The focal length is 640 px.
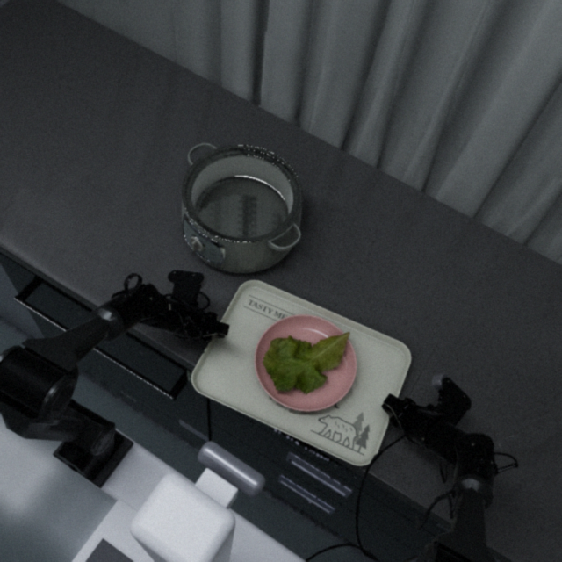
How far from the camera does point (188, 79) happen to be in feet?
5.28

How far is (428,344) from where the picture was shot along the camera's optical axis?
4.293 feet

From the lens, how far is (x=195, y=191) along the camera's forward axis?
132.8 cm

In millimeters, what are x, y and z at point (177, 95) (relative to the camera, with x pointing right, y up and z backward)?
(-254, 458, -1580)

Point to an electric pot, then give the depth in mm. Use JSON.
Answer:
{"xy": [225, 195], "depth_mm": 1378}

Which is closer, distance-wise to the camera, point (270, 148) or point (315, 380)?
point (315, 380)

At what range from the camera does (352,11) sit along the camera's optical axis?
4.036ft

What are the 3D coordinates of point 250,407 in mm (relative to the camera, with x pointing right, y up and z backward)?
(-57, -238, -1209)

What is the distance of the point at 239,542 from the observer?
1.17 metres

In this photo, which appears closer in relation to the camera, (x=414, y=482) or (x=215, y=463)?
(x=215, y=463)

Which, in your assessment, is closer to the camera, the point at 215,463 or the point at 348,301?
the point at 215,463

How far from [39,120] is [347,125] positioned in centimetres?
72.2

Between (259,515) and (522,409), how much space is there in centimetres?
96.5

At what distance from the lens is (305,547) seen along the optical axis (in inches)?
74.29

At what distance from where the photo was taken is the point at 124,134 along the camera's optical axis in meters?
1.51

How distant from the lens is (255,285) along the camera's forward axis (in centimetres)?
133.2

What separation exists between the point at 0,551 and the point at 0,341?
0.65 metres

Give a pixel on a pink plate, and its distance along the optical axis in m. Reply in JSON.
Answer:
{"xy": [288, 326], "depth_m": 1.285}

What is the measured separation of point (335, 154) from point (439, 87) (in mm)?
337

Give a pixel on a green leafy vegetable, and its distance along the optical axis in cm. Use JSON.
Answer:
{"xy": [301, 360], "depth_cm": 124.8}
